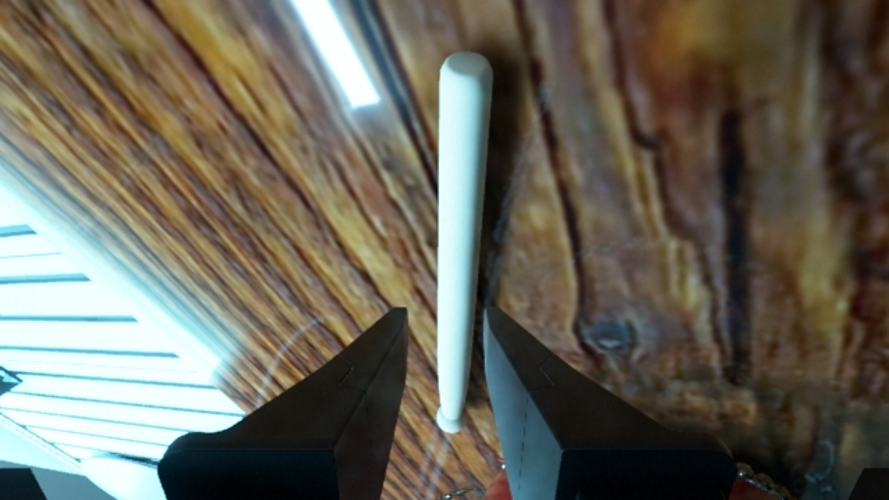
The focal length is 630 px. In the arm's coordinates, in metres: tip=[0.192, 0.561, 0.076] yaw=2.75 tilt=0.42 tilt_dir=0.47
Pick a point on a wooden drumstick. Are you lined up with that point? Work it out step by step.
Wooden drumstick: pixel (472, 93)
Spot straight below the gripper: (494, 174)
Error right in the picture ≈ -0.005 m
Error up in the picture ≈ 0.042 m
Picture right, in the arm's axes = (cos(yaw), sin(yaw)) = (cos(2.75), sin(2.75)) = (-0.924, 0.382)
Picture up, in the arm's axes = (-sin(yaw), cos(yaw)) = (-0.382, -0.924)
Move = error right × picture right + error up × picture up = -0.005 × (-0.924, 0.382) + 0.042 × (-0.382, -0.924) = (-0.011, -0.041) m
Target = tip + move = (0.192, 0.561) + (-0.011, -0.041) = (0.181, 0.520) m
Length of the move = √((-0.011)² + (-0.041)²) = 0.042 m
Lined up (within 0.02 m)? 0.042 ≥ 0.02, so no
